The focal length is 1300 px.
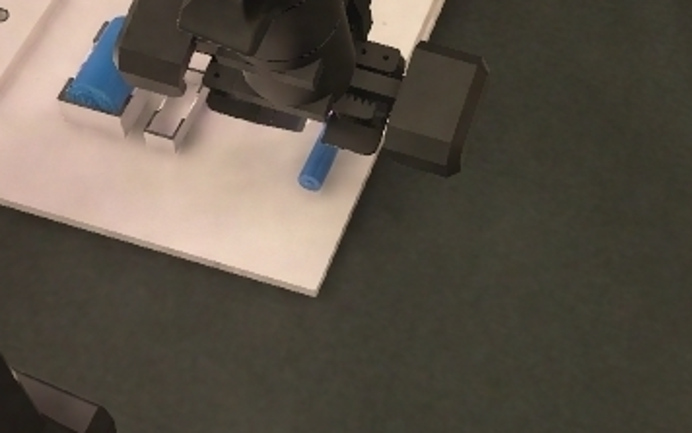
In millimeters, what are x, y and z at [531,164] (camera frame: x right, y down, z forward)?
(113, -32, 786)

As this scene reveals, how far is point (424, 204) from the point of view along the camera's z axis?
768 mm

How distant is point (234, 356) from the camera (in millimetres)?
709

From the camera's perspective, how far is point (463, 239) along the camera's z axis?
754 millimetres

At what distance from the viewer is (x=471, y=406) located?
69.2 centimetres

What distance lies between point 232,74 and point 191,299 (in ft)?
0.43

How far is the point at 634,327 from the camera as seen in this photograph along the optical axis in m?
0.72

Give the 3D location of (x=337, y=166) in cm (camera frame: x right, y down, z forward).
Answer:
(-0.5, -3.0, 77.6)

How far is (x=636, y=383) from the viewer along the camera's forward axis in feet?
2.29

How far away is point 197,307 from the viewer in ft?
2.39

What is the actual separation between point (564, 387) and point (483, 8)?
283 millimetres

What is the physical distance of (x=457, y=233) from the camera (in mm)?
756

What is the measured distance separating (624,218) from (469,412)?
16.1 centimetres

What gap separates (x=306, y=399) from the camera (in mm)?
695

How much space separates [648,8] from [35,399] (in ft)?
1.69

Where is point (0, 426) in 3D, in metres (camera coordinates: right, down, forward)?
(-0.118, 0.073, 0.461)
